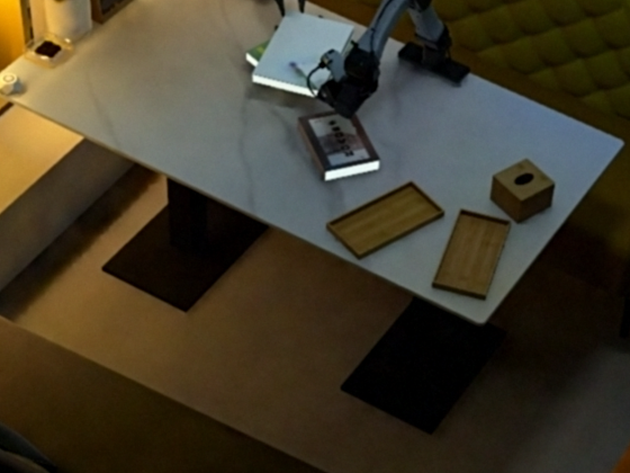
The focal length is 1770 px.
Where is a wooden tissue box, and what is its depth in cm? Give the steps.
Position in the image: (520, 203)
Endpoints: (500, 171), (544, 210)
Size in the image = √((544 - 500)² + (210 - 171)²) = 59 px
Physical size ≈ 15.2 cm
Distance = focal length × physical size / size in the image = 1770 × 15.2 / 59 = 456.0 cm
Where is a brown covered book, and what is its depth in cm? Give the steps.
Position in the image: (338, 159)
Endpoints: (312, 156), (364, 131)
Size in the image = √((364 - 312)² + (156 - 131)²) = 58 px
Physical size ≈ 15.6 cm
Distance = focal length × physical size / size in the image = 1770 × 15.6 / 58 = 476.1 cm
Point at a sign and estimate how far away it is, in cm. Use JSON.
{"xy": [105, 0], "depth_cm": 484.6}
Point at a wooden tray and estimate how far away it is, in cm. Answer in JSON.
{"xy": [381, 230], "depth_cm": 445.6}
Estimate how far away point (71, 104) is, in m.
4.637
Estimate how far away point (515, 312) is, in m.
5.343
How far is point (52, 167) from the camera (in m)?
5.128
